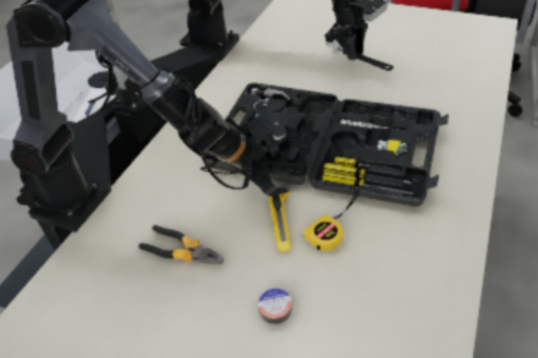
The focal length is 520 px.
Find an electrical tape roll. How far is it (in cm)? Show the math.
Pixel: (280, 303)
Endpoints: (275, 288), (275, 324)
Size in pixels = 324 - 288 = 36 px
Real size ≈ 5.4 cm
Depth = focal length * real size / size in pixels = 520 * 5.4 / 36 = 78.0 cm
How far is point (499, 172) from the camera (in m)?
2.03
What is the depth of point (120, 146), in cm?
132.5
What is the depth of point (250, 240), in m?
0.90
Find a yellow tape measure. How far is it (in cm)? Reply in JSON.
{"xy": [329, 236], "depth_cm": 87.2}
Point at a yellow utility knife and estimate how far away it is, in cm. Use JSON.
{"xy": [283, 233], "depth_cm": 90.0}
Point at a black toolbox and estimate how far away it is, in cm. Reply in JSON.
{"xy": [320, 116], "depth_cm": 110.4}
